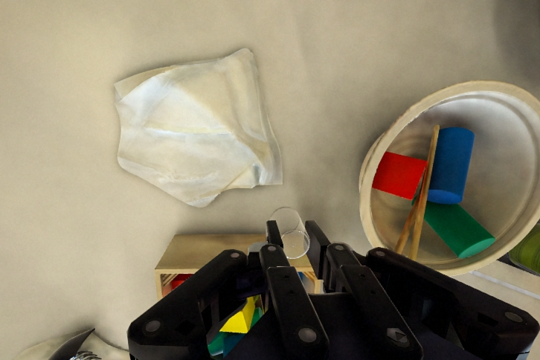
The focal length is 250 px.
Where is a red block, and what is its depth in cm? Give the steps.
Location: (390, 172)
Endpoints: (393, 194), (404, 156)
Size in pixels = sqrt((404 - 393)^2 + (194 - 156)^2) = 40 px
Physical size ≈ 2.8 cm
Distance from the camera = focal length * physical size / size in pixels = 250 * 2.8 / 40 = 17.5 cm
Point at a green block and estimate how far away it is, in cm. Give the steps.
Location: (454, 217)
Endpoints: (442, 239), (468, 213)
Size in pixels = sqrt((468 - 442)^2 + (239 - 213)^2) = 37 px
Physical size ≈ 3.0 cm
Distance from the camera = focal length * physical size / size in pixels = 250 * 3.0 / 37 = 20.3 cm
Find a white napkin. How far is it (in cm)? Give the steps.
Location: (193, 145)
Endpoints: (117, 155), (266, 113)
Size in pixels = sqrt((266 - 117)^2 + (155 - 113)^2) = 155 px
Physical size ≈ 13.6 cm
Distance from the camera = focal length * physical size / size in pixels = 250 * 13.6 / 155 = 21.9 cm
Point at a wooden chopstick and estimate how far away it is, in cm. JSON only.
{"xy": [414, 240], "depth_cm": 20.2}
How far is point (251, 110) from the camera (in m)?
0.22
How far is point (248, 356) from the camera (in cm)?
7.1
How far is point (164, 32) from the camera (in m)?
0.20
